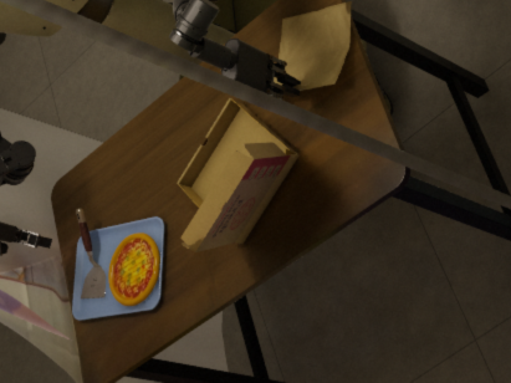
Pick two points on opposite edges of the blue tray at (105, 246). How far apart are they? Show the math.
Real size ~ 22.0 cm
Opposite edges: (118, 225), (118, 314)
Size in pixels = 314 - 225 = 89 px
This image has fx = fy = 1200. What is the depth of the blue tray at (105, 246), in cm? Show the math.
Depth = focal length * real size / size in pixels = 1200 * 22.0 / 89 = 296.6 cm
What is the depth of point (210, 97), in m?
2.889
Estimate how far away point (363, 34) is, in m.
2.891
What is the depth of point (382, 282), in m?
3.291
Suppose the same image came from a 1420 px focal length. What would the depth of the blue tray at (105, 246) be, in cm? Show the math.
Depth = focal length * real size / size in pixels = 1420 * 22.0 / 89 = 351.0 cm
